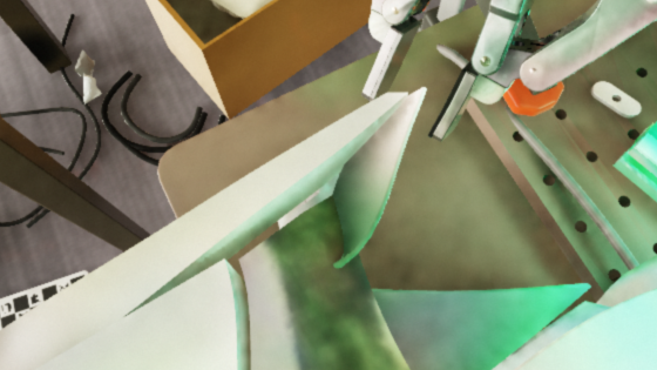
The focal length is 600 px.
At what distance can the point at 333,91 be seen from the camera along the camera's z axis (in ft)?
1.023

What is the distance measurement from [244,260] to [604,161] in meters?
0.184

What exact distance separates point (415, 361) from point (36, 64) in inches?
48.57

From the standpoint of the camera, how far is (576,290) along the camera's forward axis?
0.661 feet

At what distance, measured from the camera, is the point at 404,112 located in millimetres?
213

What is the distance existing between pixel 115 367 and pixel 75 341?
1.9 cm

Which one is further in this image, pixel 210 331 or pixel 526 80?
pixel 526 80

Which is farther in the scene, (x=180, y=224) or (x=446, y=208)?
(x=446, y=208)

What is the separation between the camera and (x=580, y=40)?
0.213 m

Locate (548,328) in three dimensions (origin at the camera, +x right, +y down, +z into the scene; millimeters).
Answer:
(76, 49, 207)

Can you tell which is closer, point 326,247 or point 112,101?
point 326,247

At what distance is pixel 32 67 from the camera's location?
1228 millimetres

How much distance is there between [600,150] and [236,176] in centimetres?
17.6

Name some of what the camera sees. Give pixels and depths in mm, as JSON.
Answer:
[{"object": "small white oblong plate", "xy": [604, 88], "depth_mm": 291}]

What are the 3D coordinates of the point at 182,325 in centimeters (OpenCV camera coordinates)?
(-4.3, 4.1, 18.2)

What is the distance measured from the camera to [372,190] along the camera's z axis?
0.680ft

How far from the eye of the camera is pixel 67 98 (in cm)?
120.4

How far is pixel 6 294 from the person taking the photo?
107.9cm
